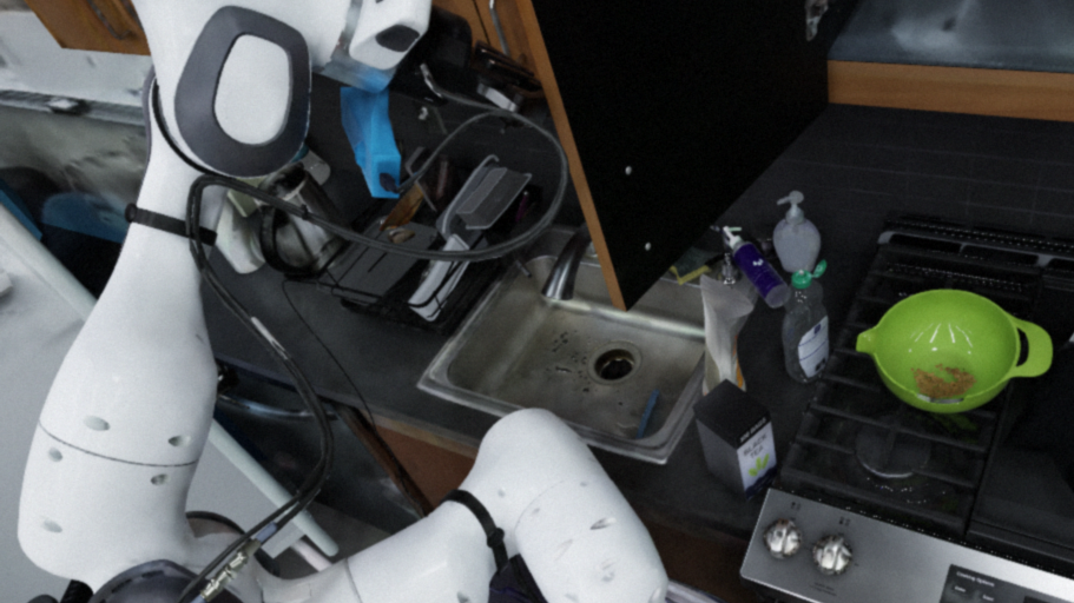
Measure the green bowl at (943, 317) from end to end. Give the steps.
Actual size ≈ 19.4 cm
Opposite edges: (884, 382), (1012, 316)
Size in the image = √((1012 − 884)² + (382 − 316)²) = 144 px
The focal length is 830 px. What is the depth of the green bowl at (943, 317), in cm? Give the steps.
Distance = focal length × actual size ÷ size in the image = 830 × 19.4 ÷ 144 = 111.8 cm
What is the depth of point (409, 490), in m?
1.969
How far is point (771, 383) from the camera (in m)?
1.402
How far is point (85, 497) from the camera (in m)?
0.577
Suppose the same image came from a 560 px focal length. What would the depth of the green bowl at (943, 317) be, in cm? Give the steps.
Distance = focal length × actual size ÷ size in the image = 560 × 19.4 ÷ 144 = 75.4 cm
